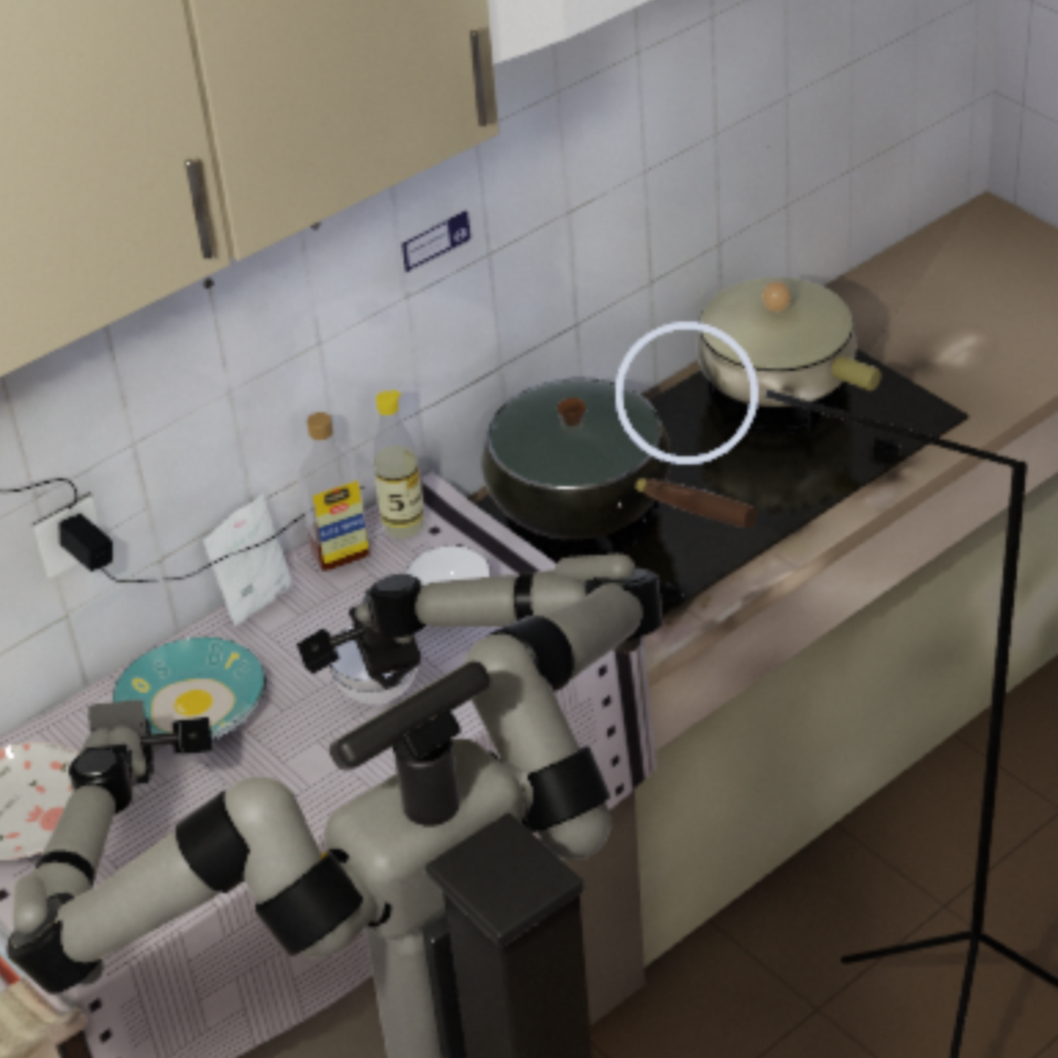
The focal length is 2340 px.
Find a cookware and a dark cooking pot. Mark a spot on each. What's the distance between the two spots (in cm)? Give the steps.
Cookware: at (768, 336), depth ≈ 357.5 cm
Dark cooking pot: at (633, 498), depth ≈ 333.5 cm
Offset across the image ≈ 31.6 cm
Depth offset = 357.5 - 333.5 = 24.0 cm
Total distance = sqrt(offset across the image^2 + depth offset^2) = sqrt(31.6^2 + 24.0^2) = 39.7 cm
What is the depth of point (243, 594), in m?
3.21
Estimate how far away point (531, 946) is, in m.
2.34
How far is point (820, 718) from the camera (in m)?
3.80
